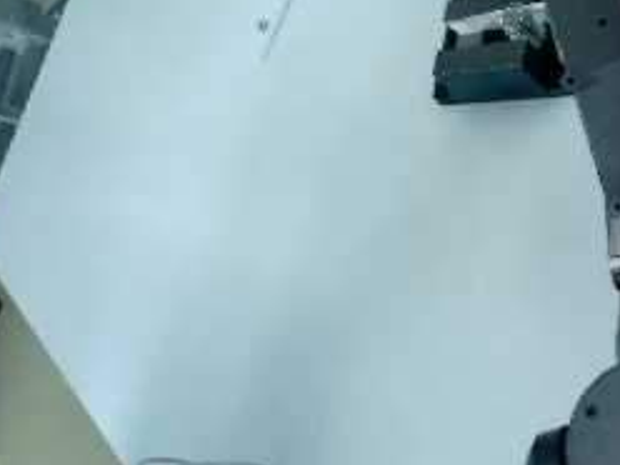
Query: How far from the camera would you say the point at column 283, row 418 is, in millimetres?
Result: 540 mm
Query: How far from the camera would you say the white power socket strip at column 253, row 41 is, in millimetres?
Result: 717 mm
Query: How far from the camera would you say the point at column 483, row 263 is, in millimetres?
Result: 414 mm
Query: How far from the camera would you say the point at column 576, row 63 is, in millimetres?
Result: 187 mm
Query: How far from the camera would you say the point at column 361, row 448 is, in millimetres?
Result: 463 mm
